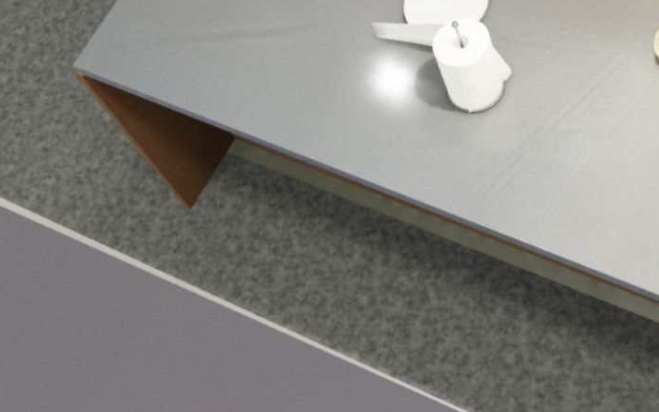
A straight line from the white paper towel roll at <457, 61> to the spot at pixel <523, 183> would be 0.35 meters long.
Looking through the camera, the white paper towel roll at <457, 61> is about 3.20 meters away.
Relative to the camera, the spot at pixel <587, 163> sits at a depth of 3.21 meters.
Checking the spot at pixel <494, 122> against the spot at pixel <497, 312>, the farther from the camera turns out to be the spot at pixel <497, 312>.
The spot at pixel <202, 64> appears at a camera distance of 3.70 meters.
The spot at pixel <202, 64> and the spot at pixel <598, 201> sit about 1.22 meters from each other.
